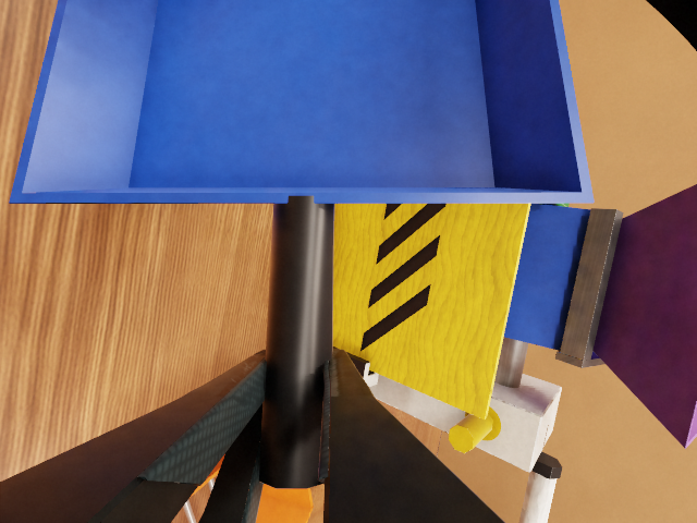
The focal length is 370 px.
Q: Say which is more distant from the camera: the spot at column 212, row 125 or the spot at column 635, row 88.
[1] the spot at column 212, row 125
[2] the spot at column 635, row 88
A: 2
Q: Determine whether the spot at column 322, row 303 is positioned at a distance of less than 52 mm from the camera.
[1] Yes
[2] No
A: 2
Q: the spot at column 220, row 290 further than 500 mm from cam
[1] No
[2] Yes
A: 1
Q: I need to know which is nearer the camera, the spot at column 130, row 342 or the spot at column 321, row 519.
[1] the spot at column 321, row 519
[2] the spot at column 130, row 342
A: 2
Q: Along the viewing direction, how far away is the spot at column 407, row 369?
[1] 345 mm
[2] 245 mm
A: 2
